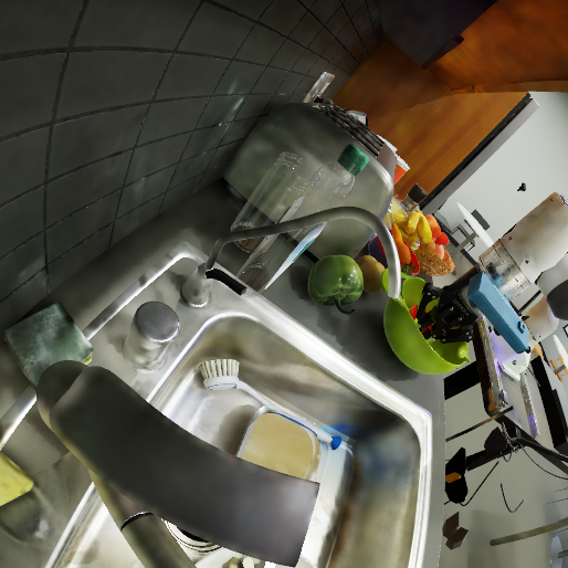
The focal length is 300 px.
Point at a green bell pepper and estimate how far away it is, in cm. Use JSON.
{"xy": [333, 290], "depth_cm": 43.6}
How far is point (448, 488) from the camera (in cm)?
56.5
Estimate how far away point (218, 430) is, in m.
0.366
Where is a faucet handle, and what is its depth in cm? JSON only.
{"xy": [232, 502], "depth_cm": 7.2}
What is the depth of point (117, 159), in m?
0.216
